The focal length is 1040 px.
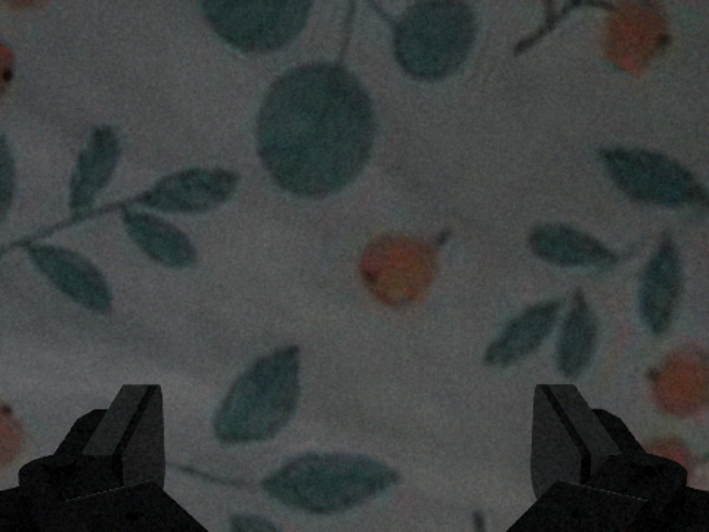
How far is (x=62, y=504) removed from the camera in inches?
5.26

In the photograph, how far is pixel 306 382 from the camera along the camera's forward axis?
0.289m

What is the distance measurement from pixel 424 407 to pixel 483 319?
30mm

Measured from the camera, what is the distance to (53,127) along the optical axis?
271 millimetres

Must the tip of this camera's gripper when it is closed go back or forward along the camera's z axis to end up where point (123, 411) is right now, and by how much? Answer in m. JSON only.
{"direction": "back", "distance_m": 0.022}

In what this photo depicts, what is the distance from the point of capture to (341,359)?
288 mm

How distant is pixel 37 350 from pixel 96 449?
12.7cm

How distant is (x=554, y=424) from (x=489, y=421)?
0.365 ft

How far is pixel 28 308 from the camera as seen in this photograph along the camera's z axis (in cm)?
28.1

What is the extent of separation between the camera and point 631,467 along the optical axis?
15.5cm

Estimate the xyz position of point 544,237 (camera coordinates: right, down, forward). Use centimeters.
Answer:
(5.1, -0.8, 28.2)

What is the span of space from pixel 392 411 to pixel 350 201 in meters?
0.061

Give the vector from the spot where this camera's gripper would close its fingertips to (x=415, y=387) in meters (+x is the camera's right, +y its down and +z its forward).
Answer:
(0.018, 0.002, 0.087)

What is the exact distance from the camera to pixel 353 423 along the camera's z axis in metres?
0.292

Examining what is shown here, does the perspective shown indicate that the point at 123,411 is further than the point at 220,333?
No

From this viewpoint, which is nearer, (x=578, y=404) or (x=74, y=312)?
(x=578, y=404)

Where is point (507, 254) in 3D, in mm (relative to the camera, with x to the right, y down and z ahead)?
(41, -3, 283)

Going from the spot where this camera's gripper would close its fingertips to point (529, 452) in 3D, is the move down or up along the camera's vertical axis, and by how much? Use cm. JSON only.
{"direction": "down", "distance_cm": 2.1}

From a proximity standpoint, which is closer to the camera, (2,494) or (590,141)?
(2,494)

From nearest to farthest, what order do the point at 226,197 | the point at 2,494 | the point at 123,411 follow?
the point at 2,494 → the point at 123,411 → the point at 226,197

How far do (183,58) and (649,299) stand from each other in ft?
0.463

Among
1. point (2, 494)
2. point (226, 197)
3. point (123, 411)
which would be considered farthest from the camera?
point (226, 197)

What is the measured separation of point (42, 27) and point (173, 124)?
4.1 cm

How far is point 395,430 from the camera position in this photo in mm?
293

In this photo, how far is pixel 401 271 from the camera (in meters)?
0.283

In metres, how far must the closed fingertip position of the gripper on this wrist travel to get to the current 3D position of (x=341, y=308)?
0.084

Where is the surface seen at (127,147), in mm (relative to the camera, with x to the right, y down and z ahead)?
(-60, -31, 273)
